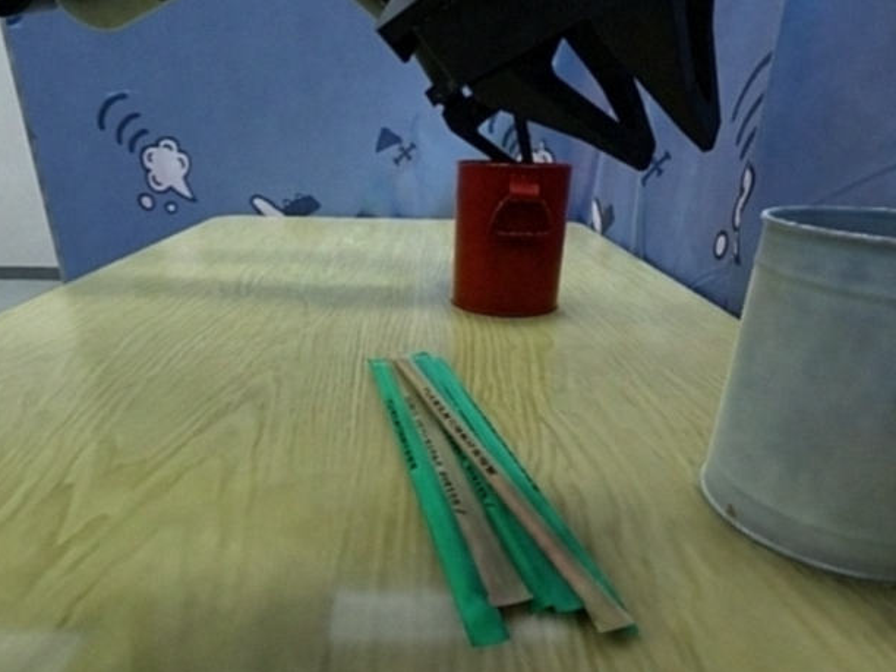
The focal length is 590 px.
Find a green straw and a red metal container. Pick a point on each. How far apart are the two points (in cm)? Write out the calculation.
Green straw: pixel (479, 486), depth ~ 24.9 cm
Red metal container: pixel (488, 233), depth ~ 46.4 cm
Difference across the image ~ 16.7 cm
Depth difference = 46.4 - 24.9 = 21.5 cm
Distance = sqrt(difference across the image**2 + depth difference**2) = sqrt(16.7**2 + 21.5**2) = 27.2 cm
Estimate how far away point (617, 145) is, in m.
0.212
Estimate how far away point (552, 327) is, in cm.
47.0
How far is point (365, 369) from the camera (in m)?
0.380
